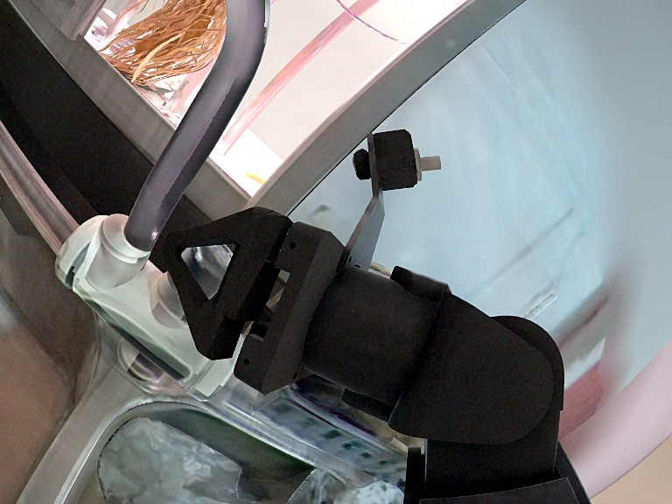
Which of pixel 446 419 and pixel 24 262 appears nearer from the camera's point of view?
pixel 446 419

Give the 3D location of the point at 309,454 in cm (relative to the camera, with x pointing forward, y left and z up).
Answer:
(27.5, 2.9, -22.2)

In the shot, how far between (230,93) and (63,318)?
1.012ft

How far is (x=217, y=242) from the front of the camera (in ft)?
0.455

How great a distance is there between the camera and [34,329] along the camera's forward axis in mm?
234

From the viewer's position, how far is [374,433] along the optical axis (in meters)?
0.192

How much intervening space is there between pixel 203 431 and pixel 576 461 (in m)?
1.475

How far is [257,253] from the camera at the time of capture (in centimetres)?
11.1

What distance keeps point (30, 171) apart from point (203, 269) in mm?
274

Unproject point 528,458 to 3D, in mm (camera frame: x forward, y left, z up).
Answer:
(82, -77, -82)

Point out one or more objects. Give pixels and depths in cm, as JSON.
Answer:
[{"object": "chrome tap spout", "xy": [147, 220], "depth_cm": 15.3}]

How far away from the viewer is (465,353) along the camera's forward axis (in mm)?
93

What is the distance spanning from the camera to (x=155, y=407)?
20.6 centimetres

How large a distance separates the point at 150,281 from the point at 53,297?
183 millimetres

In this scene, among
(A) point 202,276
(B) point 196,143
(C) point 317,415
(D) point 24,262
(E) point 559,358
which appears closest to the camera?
(E) point 559,358

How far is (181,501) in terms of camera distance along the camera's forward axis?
16.5 centimetres

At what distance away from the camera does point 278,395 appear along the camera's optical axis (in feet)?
0.581
